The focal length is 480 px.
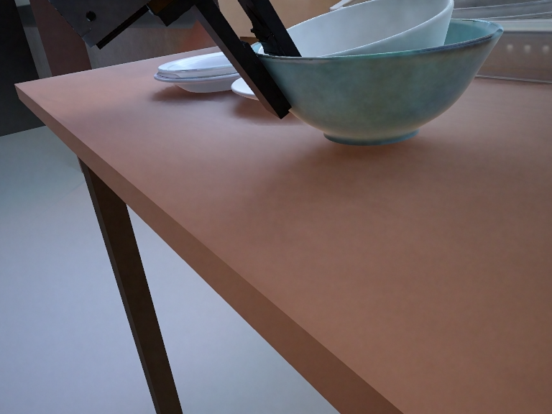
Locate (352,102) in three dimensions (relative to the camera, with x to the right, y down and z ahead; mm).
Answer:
(40, -55, 253)

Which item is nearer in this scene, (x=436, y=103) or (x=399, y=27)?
(x=436, y=103)

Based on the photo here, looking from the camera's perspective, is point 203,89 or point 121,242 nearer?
point 203,89

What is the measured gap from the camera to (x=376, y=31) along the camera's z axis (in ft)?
1.09

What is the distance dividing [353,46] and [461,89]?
10.0cm

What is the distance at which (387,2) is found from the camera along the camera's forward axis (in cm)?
32.4

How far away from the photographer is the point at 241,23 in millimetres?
848

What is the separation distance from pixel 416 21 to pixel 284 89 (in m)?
0.11

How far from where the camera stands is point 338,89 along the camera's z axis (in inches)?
9.77

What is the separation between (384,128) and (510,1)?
34.0 cm

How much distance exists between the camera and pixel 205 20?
0.25 meters

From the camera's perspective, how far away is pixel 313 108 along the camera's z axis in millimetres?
268

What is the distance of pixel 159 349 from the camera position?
973 millimetres

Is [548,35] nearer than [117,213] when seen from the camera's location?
Yes

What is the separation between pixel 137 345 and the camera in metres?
0.97

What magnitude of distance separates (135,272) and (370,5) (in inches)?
27.45

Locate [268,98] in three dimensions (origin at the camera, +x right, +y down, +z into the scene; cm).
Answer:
(-0.4, -6.2, 27.4)
